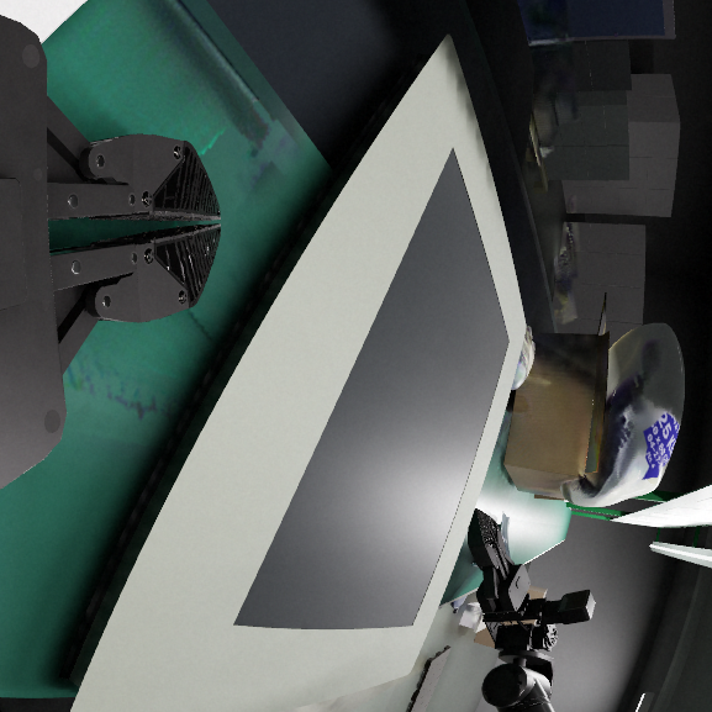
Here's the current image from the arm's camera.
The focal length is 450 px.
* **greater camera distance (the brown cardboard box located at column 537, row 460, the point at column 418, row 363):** The brown cardboard box located at column 537, row 460
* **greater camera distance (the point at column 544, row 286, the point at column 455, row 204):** The point at column 544, row 286
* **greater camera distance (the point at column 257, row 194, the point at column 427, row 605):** The point at column 427, row 605
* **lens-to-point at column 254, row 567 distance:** 222 millimetres
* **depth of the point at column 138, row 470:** 195 millimetres
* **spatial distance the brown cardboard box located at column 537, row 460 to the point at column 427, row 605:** 388 millimetres
